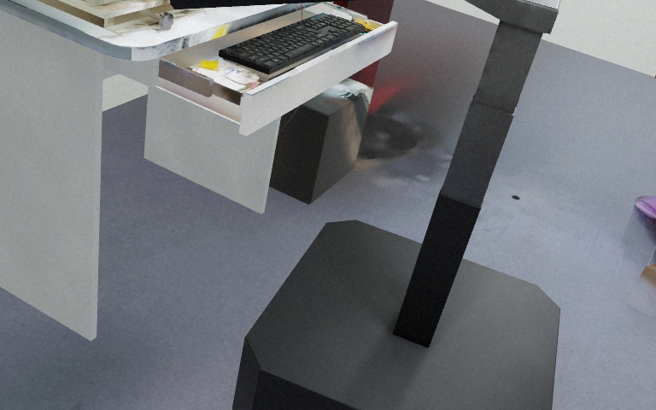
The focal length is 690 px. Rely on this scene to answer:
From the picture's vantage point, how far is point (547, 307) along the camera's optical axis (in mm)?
1633

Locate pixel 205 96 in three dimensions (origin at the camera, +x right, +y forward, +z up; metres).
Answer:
(-0.217, 1.220, 0.193)

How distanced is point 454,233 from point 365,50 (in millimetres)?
516

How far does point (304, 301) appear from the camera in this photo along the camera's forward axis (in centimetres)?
147.8

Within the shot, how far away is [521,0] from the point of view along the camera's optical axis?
1.059 metres

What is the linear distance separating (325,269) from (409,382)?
358 mm

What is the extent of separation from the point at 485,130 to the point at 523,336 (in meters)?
0.565

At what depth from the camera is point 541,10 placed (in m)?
1.055

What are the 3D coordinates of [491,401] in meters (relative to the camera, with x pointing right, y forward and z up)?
(0.317, 1.335, -0.382)

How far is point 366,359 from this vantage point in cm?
136.6

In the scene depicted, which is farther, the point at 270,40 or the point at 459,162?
the point at 270,40

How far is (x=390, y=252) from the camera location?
66.78 inches

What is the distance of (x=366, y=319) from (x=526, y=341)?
1.181ft

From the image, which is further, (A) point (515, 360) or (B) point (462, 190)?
(A) point (515, 360)

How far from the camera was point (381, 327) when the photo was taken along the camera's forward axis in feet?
4.771

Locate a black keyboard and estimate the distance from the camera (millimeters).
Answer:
(295, 45), 1439 millimeters

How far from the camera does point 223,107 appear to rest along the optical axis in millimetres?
1228
